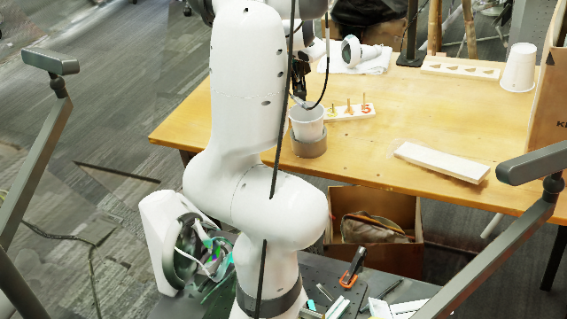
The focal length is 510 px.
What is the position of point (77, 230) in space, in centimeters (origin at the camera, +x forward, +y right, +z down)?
(238.4, -95.7, 33.1)

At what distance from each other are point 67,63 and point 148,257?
1.450 metres

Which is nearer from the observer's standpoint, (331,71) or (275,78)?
(275,78)

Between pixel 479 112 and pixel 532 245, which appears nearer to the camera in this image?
pixel 479 112

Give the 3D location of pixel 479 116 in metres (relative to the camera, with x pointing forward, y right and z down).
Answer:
(1.303, 0.498, -0.109)

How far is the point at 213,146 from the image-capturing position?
2.436 ft

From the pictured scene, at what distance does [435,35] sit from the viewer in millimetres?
2380

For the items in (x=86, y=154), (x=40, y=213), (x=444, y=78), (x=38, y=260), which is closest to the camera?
(x=444, y=78)

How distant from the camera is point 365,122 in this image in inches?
52.75

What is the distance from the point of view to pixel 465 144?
4.017 ft

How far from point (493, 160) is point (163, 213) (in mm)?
744

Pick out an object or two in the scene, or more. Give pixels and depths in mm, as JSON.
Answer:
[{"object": "white paper cup", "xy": [524, 73], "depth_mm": 1332}, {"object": "wooden board", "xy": [480, 75], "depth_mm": 1421}, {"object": "grey tape roll", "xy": [314, 146], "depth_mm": 1228}]

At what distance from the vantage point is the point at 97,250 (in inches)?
89.00

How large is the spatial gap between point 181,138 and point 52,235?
134.1cm

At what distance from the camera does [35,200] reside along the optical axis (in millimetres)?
2589

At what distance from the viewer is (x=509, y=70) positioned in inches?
53.10

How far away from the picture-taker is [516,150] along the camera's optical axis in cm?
118.9

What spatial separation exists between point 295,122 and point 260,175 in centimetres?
44.8
